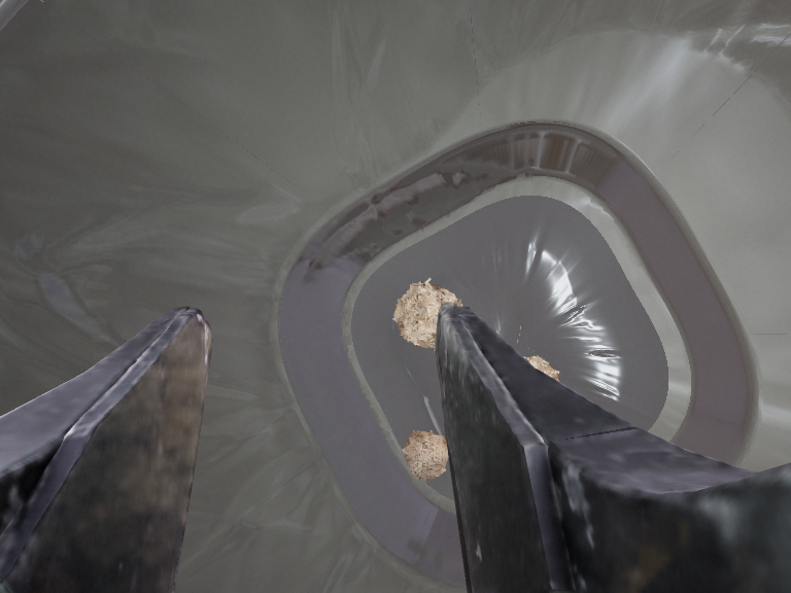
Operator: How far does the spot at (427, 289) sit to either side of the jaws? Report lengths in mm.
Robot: Right 48 millimeters
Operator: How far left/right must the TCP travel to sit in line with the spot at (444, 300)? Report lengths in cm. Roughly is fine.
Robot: Right 6 centimeters
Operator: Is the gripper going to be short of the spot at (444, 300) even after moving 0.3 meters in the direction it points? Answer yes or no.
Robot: No
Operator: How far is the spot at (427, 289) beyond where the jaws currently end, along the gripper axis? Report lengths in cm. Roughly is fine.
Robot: Roughly 16 centimeters
